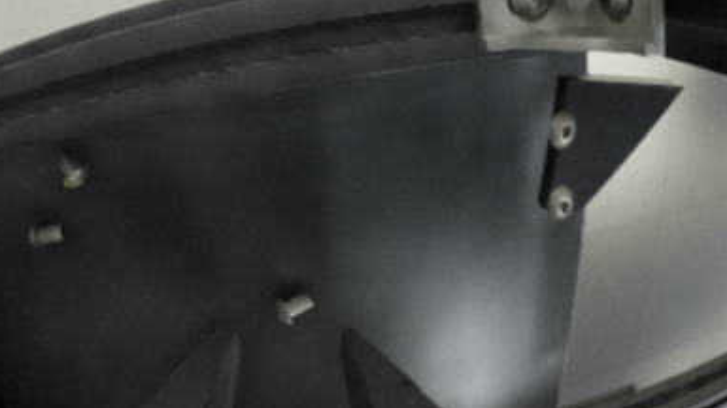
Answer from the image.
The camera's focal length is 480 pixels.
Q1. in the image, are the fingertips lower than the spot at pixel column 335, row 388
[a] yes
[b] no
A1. b

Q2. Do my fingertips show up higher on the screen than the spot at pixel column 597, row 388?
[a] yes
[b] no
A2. a

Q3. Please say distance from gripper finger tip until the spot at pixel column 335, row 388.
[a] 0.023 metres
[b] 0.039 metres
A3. b

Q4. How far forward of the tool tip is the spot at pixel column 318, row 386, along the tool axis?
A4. 0.014 metres

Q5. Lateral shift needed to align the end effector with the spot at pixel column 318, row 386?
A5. 0.008 metres right

